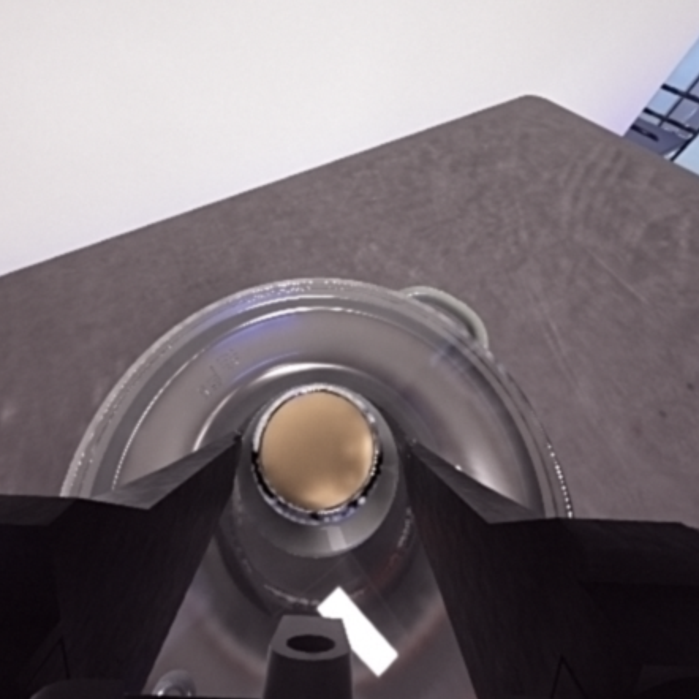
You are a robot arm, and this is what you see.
| range delta pixel (533, 211) minus pixel (138, 581) | 0.402 meters |
| pixel (574, 342) distance from lens | 0.373 meters |
| distance from camera to pixel (522, 514) | 0.083 meters |
